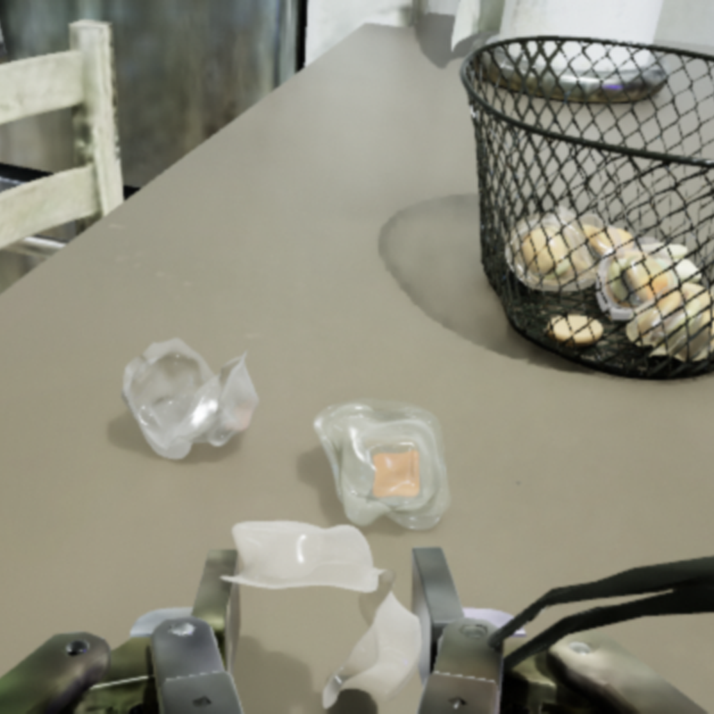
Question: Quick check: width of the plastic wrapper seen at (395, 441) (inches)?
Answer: 1.6 in.

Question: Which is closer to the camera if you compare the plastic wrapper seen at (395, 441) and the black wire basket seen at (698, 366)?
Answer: The plastic wrapper.

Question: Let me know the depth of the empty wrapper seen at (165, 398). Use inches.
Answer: 13.5 in.

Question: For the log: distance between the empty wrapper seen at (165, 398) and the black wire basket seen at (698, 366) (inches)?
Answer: 9.2 in.

